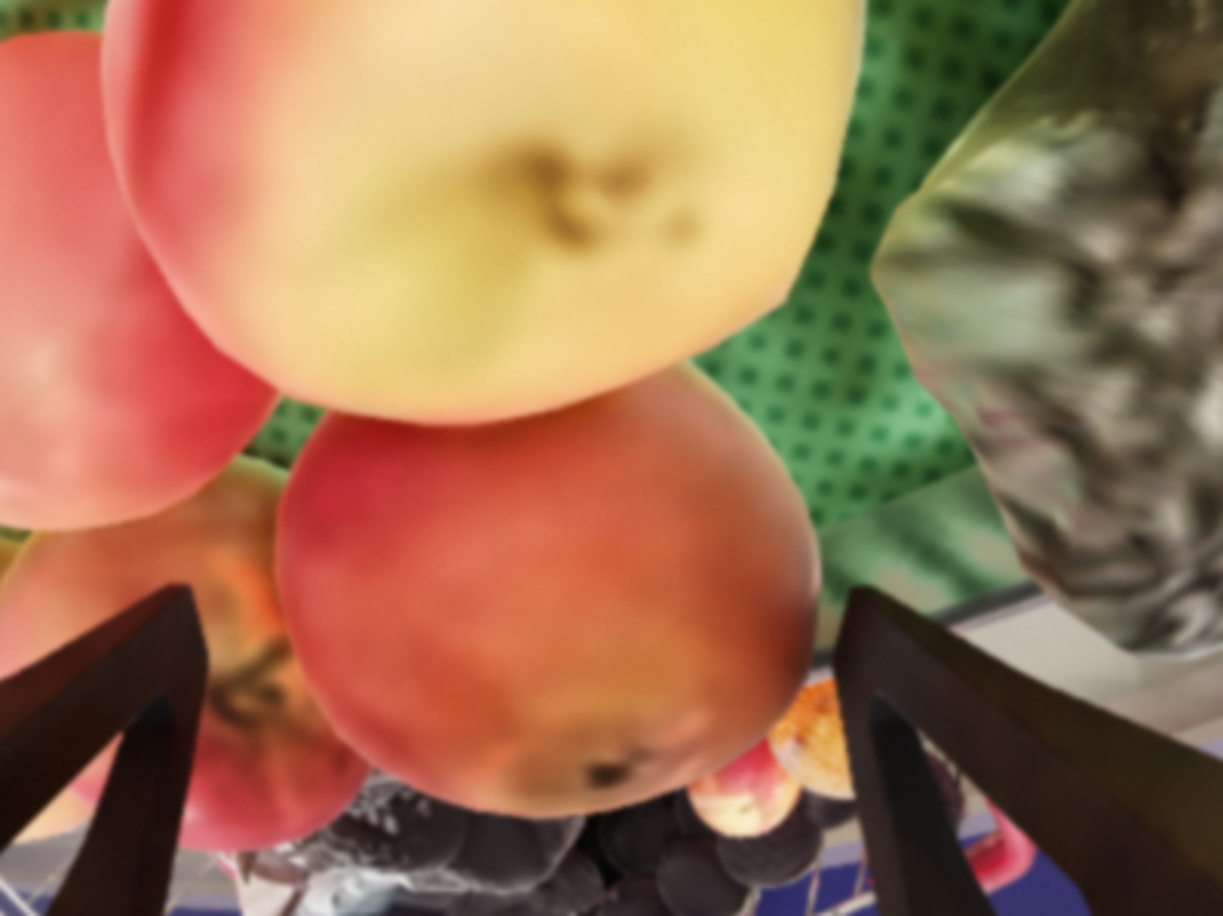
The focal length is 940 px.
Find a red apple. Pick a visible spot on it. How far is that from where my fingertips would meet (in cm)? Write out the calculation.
Where the fingertips would meet: at (521, 630), depth: about 11.6 cm
Red apple: at (648, 568), depth: about 9.7 cm
Forward = object depth - fingertip depth = 9.7 - 11.6 = -1.9 cm
Right of the fingertips: about 1.4 cm
Down from the fingertips: about -1.2 cm
Total distance = sqrt(forward^2 + right^2 + down^2) = sqrt((-1.9)^2 + 1.4^2 + (-1.2)^2) = 2.6 cm
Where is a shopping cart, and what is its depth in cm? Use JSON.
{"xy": [859, 899], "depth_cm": 51.2}
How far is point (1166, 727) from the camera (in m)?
1.07
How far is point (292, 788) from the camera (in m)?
0.14
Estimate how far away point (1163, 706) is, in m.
1.10
